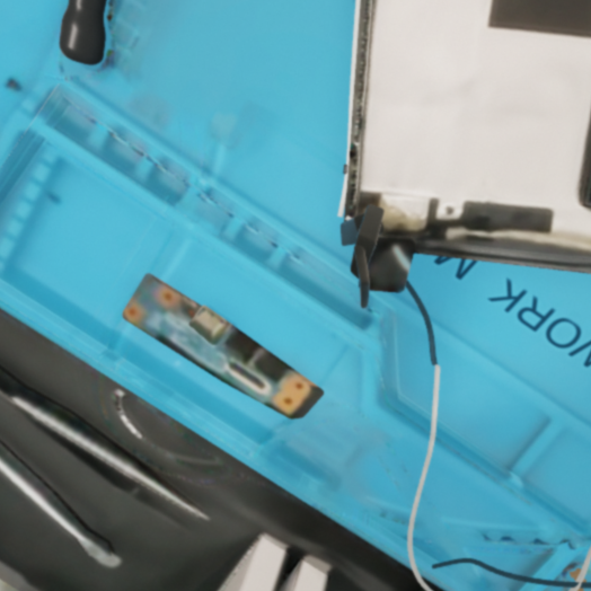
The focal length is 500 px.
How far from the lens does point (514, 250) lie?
16.4cm

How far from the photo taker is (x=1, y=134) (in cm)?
20.1

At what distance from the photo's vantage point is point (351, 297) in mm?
185

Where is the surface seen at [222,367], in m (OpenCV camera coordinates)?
(-0.025, 0.027, 0.200)

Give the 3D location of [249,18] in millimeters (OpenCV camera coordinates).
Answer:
(-14, -94, 171)

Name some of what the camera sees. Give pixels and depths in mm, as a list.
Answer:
- small circuit board (268,388): 198 mm

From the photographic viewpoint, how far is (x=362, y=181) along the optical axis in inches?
6.75

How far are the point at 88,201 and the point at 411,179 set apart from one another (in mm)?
119

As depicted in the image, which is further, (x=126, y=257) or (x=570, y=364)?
(x=126, y=257)

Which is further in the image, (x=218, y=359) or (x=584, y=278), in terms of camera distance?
(x=218, y=359)

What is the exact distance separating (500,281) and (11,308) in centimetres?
18.7

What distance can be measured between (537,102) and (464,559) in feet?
0.562

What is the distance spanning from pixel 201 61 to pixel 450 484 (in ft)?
0.596

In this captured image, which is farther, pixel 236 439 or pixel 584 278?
pixel 236 439

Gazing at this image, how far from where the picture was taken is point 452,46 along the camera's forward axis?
154mm

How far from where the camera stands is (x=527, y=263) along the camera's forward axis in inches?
6.26

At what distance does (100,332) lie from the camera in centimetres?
21.1

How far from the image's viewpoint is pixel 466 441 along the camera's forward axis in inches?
7.36
